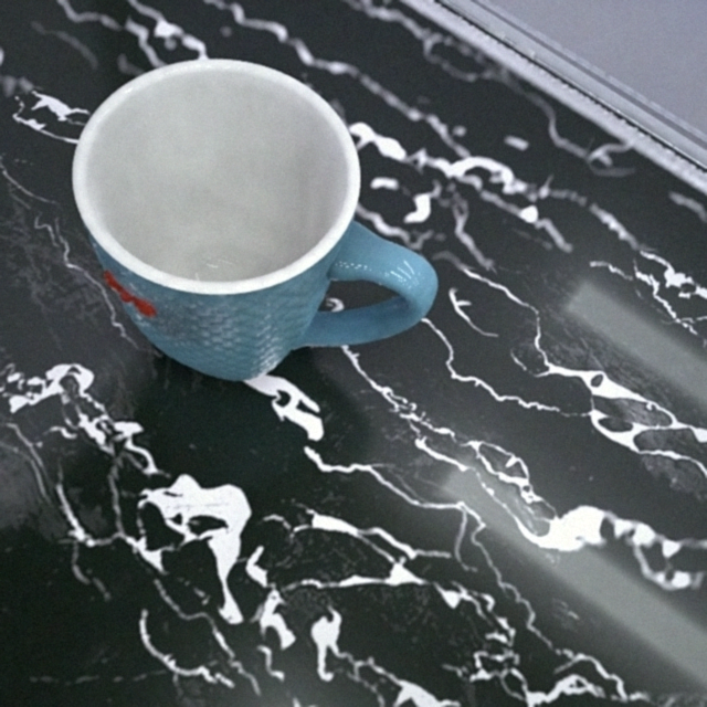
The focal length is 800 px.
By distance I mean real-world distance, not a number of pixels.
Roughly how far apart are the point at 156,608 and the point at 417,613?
3.69 inches

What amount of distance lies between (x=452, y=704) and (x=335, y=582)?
5.9cm

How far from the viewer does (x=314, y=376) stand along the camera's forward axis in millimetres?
328

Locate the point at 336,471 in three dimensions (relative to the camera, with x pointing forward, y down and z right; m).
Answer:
(0.313, 0.046, -0.007)

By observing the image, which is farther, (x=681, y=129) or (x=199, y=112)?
(x=681, y=129)

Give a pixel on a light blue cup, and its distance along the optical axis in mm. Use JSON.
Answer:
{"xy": [201, 201], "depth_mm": 308}

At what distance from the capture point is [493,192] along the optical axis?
37.4 centimetres

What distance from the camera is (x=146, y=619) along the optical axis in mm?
284

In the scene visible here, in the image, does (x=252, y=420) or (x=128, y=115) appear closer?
(x=128, y=115)

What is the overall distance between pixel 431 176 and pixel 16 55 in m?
0.202

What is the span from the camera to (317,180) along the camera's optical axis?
27.6 centimetres

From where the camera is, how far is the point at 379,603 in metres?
0.294

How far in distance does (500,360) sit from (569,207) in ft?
0.292

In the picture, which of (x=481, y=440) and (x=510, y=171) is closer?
(x=481, y=440)

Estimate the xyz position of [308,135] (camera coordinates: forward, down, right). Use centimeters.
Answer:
(26.4, -7.2, -1.5)

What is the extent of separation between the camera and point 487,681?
0.944 feet

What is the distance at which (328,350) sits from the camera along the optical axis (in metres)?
0.333

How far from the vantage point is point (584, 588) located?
0.305 meters
